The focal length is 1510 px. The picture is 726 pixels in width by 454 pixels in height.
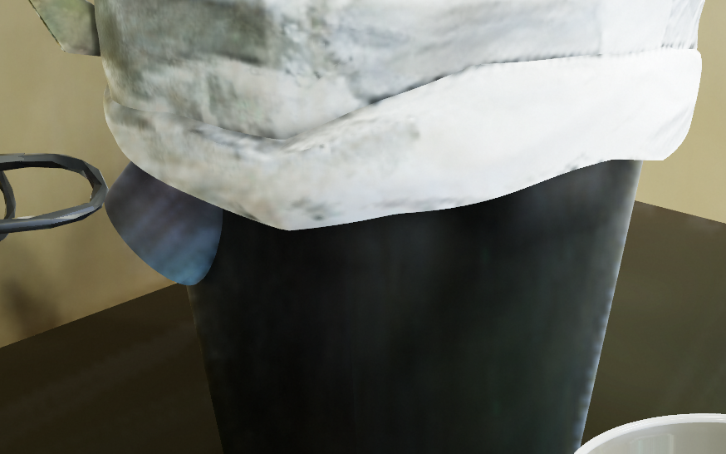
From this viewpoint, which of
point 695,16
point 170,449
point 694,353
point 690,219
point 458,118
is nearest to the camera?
point 458,118

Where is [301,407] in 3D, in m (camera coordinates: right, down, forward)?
(-0.028, 0.080, 0.674)

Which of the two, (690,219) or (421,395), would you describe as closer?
(421,395)

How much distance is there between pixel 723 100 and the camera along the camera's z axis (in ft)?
5.14

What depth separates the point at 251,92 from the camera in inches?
23.14

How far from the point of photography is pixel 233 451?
2.397 feet

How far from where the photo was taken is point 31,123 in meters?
0.94

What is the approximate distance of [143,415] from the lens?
851mm

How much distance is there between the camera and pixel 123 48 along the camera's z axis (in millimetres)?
634

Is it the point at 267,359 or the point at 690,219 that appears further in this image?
the point at 690,219

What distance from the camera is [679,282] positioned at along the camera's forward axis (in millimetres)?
1029

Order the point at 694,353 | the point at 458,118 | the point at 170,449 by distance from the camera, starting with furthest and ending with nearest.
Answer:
the point at 694,353 → the point at 170,449 → the point at 458,118

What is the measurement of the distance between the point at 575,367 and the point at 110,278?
41.8 cm

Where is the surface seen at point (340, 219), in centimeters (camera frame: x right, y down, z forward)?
(-0.9, -0.3, 59.6)

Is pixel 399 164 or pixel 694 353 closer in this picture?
pixel 399 164

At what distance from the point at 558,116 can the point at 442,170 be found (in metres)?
0.05

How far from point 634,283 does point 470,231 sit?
431 mm

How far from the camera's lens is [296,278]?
0.64 meters

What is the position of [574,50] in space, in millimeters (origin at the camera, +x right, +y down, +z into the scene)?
(82, -68, 587)

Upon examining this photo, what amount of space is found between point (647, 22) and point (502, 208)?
0.310ft

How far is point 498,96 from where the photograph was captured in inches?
22.46

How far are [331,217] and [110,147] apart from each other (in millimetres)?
428

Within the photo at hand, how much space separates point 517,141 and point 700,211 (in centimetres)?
104.6
